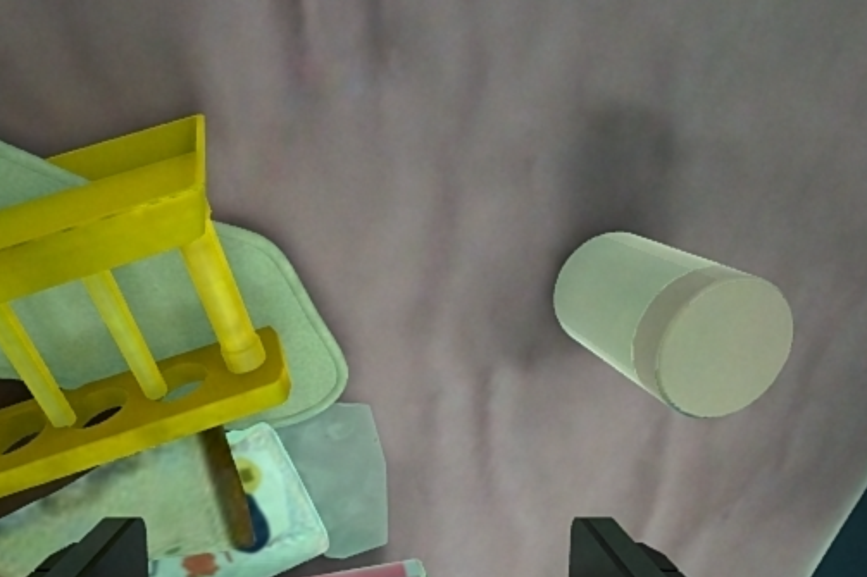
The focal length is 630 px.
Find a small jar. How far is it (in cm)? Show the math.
Location: (609, 283)
Edge pixels: (589, 349), (659, 242)
Apparent size = √((659 - 589)² + (349 - 242)²) = 128 px
True size ≈ 4.8 cm
Distance = focal length × true size / apparent size = 630 × 4.8 / 128 = 23.6 cm
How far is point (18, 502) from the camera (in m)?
0.26
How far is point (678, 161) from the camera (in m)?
0.26
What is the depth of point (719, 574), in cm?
35.2
